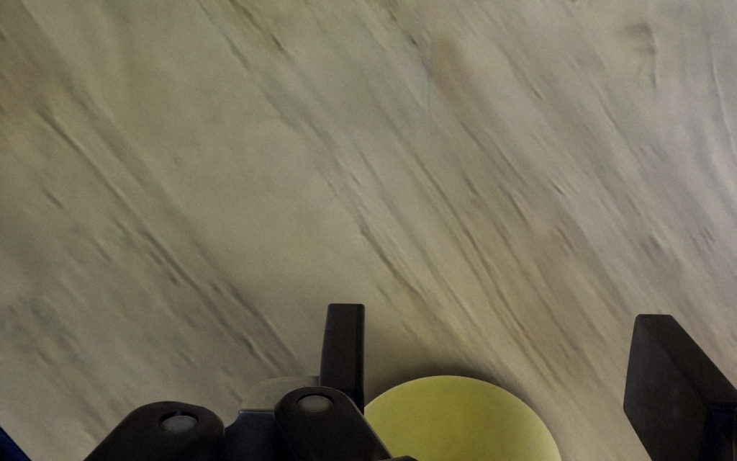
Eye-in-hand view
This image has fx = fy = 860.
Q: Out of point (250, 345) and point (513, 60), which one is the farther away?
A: Point (250, 345).
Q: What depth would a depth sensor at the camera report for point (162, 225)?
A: About 31.2 centimeters.
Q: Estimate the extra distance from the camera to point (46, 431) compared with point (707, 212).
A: About 5.2 centimeters.
